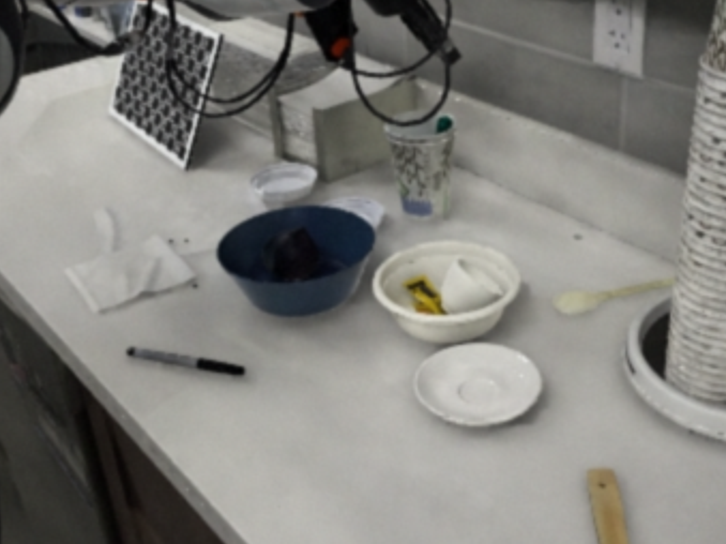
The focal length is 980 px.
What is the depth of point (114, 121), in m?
1.627
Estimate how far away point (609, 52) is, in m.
1.115
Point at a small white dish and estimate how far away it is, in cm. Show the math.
Position in the image: (493, 375)
Edges: (413, 384), (541, 384)
Size in the image = 541 - 413 = 128 px
Physical size ≈ 12.1 cm
Distance = focal length × physical size / size in the image = 980 × 12.1 / 128 = 92.6 cm
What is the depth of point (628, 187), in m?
1.146
